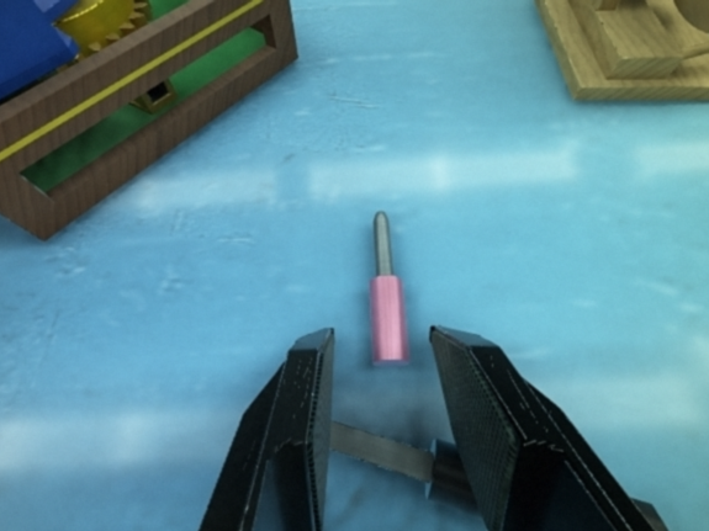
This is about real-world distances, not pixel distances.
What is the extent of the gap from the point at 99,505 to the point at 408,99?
0.196 meters

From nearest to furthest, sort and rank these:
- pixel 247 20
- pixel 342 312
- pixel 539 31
pixel 342 312
pixel 247 20
pixel 539 31

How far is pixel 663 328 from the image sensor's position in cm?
11.4

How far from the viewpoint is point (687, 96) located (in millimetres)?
161

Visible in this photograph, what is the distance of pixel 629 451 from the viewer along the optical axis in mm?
97

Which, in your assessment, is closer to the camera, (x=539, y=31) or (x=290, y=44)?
(x=290, y=44)

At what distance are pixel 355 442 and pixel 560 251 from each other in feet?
0.328

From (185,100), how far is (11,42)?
0.193ft

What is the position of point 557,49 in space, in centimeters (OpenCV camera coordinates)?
(10.4, -11.2, 17.7)

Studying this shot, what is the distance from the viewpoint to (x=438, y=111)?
163mm

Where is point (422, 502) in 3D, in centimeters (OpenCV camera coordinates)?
(1.8, 6.4, 9.1)

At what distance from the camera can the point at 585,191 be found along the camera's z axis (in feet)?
0.459

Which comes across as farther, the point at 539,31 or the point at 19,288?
the point at 539,31

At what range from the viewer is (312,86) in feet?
0.566

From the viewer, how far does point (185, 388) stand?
10.4 cm

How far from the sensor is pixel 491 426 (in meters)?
0.062

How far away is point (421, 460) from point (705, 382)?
3.65 inches
